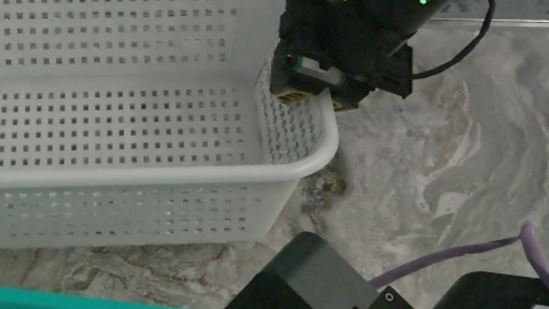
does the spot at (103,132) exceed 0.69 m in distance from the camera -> yes
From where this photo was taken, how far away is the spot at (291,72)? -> Measured from the camera, the spot at (291,72) is 1.05 m away.
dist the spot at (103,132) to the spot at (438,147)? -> The distance of the spot at (103,132) from the spot at (438,147) is about 0.28 m.
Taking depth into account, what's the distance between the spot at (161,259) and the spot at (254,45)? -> The segment joining the spot at (161,259) and the spot at (254,45) has a length of 0.20 m.
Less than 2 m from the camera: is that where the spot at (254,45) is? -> yes
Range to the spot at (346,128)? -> From the viewpoint of this photo, the spot at (346,128) is 1.27 m away.
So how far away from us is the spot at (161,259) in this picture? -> The spot at (161,259) sits 1.16 m from the camera.
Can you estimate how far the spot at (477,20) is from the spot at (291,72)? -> Going straight from the spot at (291,72) to the spot at (477,20) covers 0.40 m.
